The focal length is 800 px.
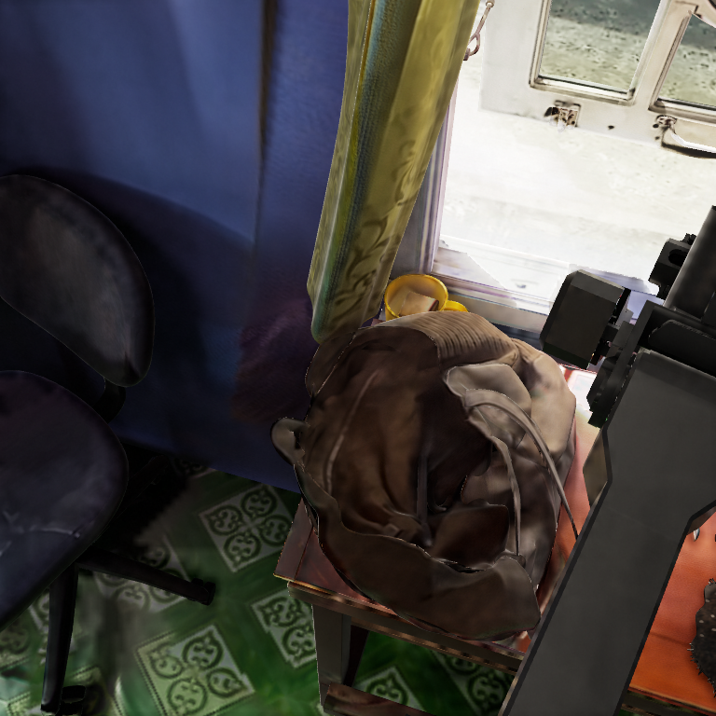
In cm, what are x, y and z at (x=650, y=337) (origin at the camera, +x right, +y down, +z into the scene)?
(15.0, -1.1, 40.9)

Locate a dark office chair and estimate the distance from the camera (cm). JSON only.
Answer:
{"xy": [49, 455], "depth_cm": 120.6}

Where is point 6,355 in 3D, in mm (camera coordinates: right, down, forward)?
(-673, -4, 1526)

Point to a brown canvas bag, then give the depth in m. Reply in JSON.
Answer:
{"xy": [478, 497], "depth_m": 0.765}

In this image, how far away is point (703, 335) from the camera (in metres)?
0.398

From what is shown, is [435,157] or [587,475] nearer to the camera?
[587,475]

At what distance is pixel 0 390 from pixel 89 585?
1.497ft

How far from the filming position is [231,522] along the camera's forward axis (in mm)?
1596

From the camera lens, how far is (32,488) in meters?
1.170

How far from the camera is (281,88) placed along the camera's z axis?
32.16 inches

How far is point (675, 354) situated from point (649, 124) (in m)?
0.666

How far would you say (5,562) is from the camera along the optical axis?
1106mm

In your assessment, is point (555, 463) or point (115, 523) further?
point (115, 523)

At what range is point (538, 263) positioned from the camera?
937 mm

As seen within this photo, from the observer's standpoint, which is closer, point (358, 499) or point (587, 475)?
point (587, 475)

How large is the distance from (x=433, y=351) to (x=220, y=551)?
2.996ft

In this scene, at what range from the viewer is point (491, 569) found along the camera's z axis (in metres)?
0.681

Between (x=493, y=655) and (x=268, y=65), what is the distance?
2.039 feet

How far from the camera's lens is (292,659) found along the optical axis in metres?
1.444
